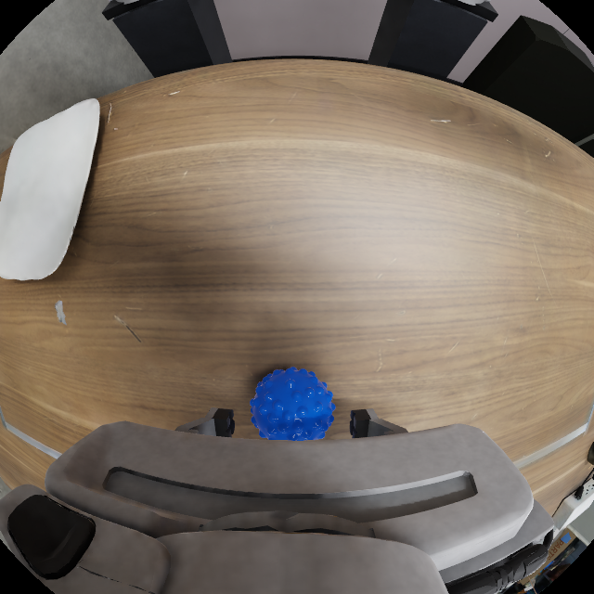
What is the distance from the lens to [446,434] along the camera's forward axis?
0.102 m

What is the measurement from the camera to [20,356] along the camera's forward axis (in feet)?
0.692

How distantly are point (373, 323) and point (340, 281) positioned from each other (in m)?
0.043

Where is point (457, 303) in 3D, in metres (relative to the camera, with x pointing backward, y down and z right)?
(-0.204, 0.006, 0.141)

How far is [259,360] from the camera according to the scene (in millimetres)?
207

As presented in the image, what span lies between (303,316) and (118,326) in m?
0.172

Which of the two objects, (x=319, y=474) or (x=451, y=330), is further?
(x=451, y=330)

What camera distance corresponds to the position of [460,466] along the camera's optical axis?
0.077 metres

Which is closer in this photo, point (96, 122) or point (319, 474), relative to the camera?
point (319, 474)

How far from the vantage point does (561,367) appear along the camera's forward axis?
207 millimetres

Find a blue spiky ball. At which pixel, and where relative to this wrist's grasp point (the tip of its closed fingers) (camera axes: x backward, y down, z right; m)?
[282, 404], offset (0.004, -0.013, -0.006)

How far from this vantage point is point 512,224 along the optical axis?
19.9 cm

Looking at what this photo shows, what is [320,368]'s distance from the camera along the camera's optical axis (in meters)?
0.207

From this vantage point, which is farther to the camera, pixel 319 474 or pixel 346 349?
pixel 346 349

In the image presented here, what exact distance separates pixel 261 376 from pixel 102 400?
182 millimetres

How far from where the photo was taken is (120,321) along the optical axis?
20.6 centimetres

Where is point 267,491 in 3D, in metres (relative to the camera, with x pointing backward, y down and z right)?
(-0.076, 0.069, -0.010)

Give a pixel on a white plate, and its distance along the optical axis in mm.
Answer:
(56, 180), 193 mm

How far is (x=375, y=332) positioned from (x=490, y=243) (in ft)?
0.474
